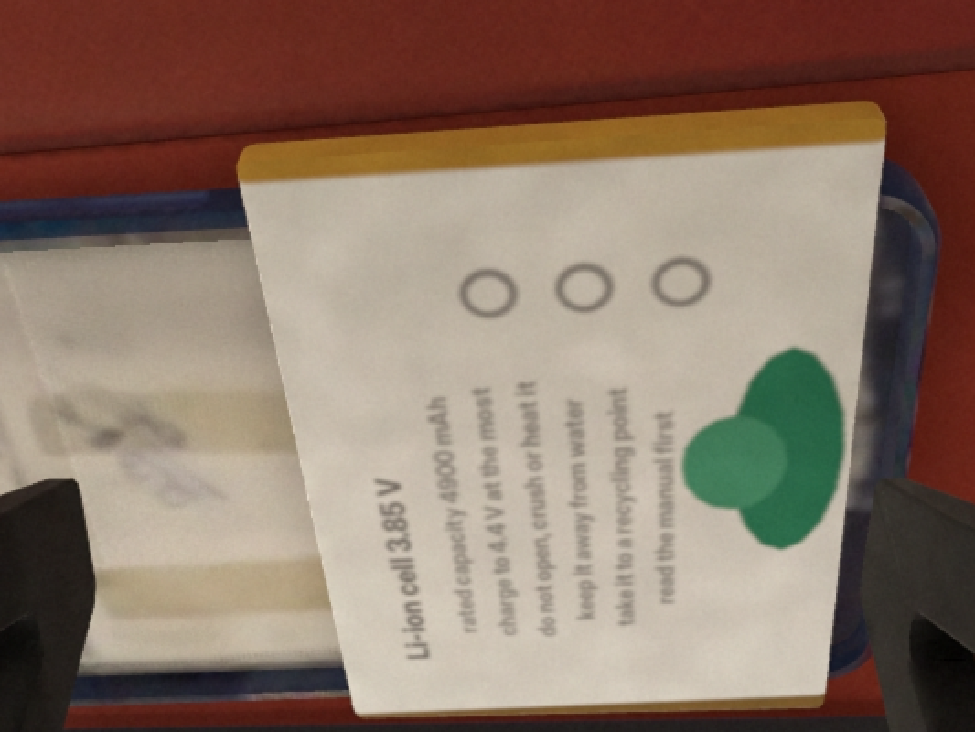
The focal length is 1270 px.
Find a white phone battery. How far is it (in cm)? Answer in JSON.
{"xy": [520, 333], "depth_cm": 13.5}
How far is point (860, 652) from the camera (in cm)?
17.0
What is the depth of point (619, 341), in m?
0.136
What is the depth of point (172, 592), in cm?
17.1
